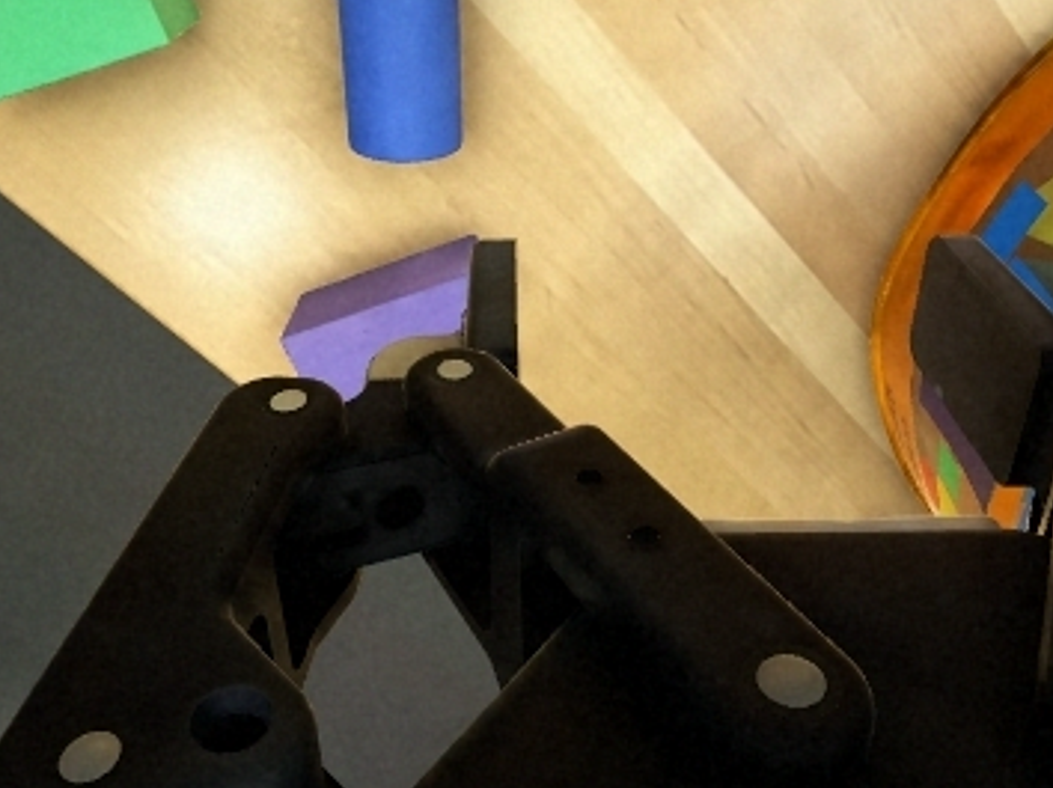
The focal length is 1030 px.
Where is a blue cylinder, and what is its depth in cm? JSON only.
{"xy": [403, 93], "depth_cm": 32.9}
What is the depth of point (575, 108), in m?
0.37
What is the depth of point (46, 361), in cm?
159.7
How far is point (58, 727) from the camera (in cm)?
7.5
